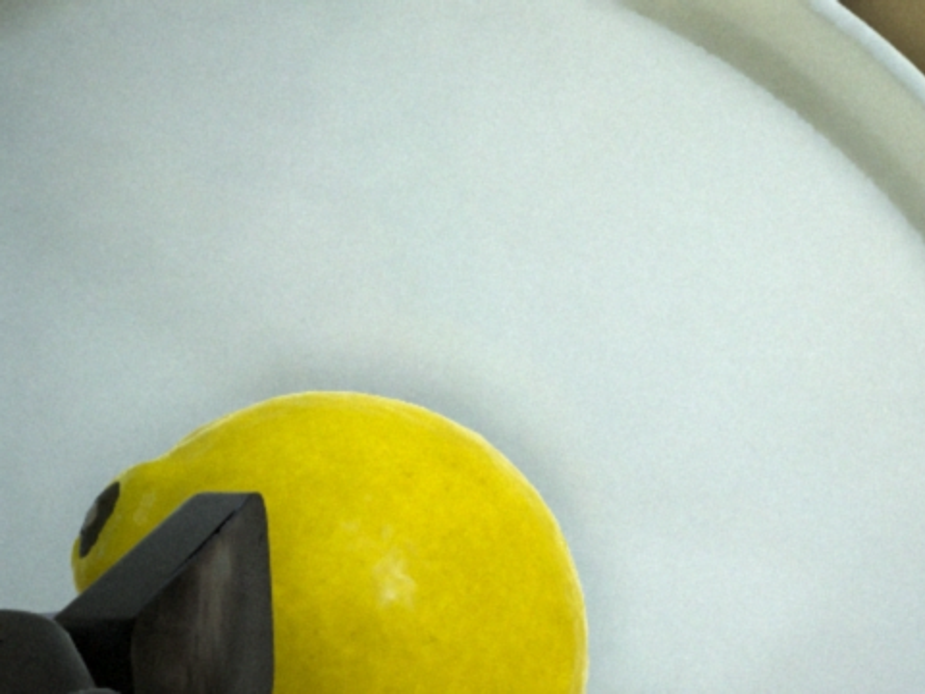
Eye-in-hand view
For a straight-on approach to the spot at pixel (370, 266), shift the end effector 41 mm to the left and 24 mm up.
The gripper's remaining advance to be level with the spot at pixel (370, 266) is 80 mm.
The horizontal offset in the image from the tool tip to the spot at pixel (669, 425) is 8 mm to the right.
